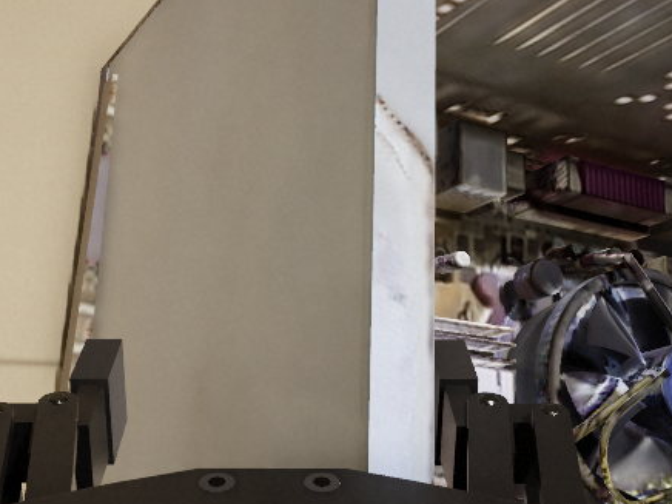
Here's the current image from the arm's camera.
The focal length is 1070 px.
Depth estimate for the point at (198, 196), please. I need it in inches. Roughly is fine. Its depth is about 10 in.
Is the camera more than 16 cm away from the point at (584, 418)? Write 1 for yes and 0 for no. 1
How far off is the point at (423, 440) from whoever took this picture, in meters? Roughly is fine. Looks like 0.18 m.
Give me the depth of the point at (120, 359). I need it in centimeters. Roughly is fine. The point at (120, 359) sits about 20 cm away.
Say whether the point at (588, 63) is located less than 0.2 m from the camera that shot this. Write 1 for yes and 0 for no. 0
